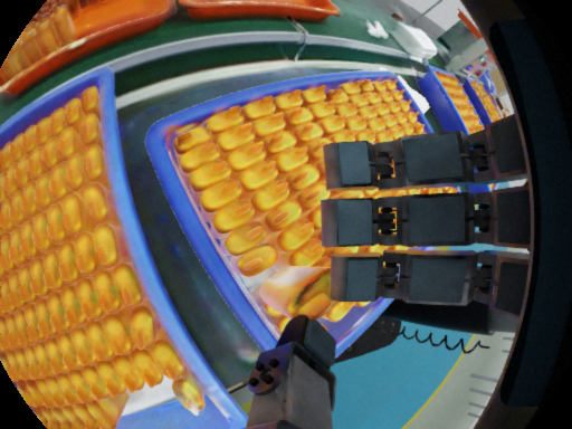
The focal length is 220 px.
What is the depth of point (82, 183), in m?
0.151
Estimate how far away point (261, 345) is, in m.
0.182
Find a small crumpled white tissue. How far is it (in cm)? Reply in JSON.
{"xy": [373, 30], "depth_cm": 38.2}
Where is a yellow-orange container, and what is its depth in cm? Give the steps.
Location: (230, 244)
Edge pixels: (237, 229), (250, 250)
Apparent size = √((250 − 237)² + (250 − 229)²) = 25 px
True size ≈ 2.3 cm
Distance = focal length × true size / apparent size = 220 × 2.3 / 25 = 20.2 cm
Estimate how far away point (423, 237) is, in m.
0.093
